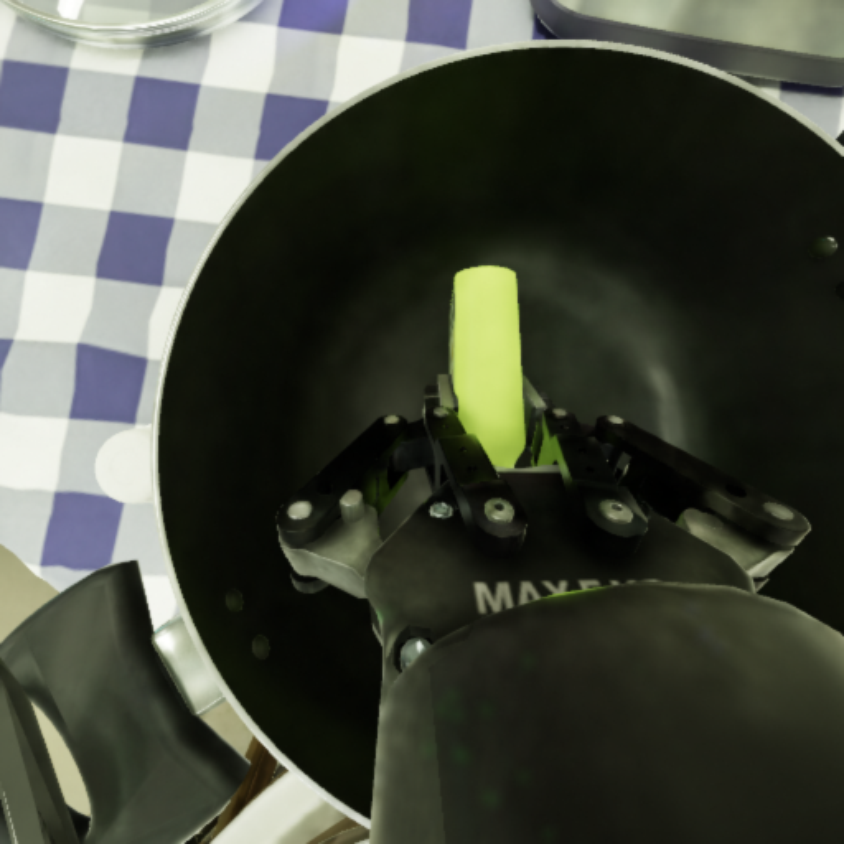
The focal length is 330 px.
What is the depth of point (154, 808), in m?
0.092
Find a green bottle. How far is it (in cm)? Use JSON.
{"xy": [487, 412], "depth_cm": 13.4}
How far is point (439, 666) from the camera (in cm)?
4.2
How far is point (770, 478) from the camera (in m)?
0.152
